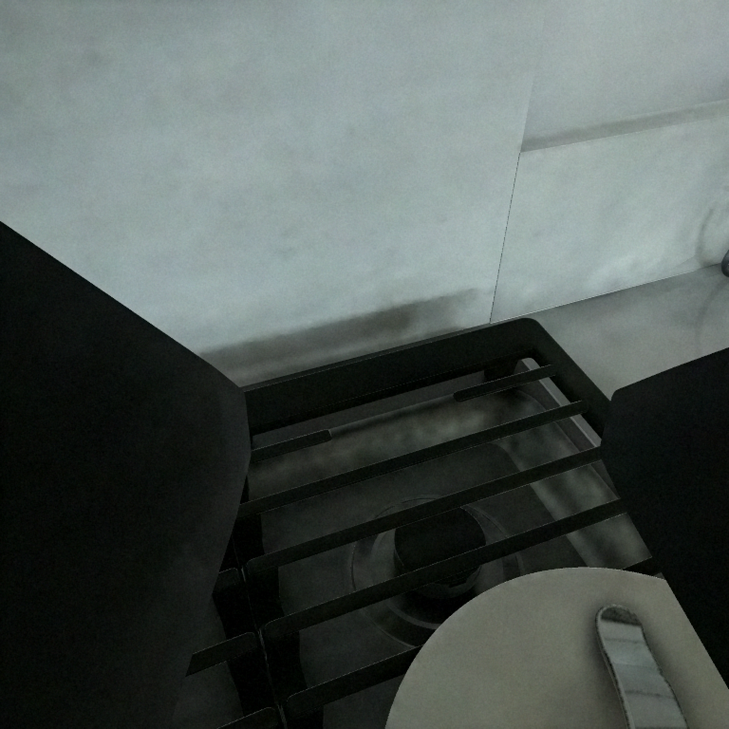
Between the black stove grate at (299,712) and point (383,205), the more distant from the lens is point (383,205).
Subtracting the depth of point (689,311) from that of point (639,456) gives -46.8 cm.
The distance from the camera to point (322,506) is 42.5 cm.
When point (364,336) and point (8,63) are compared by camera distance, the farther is point (364,336).
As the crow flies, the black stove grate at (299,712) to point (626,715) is 13.1 cm.
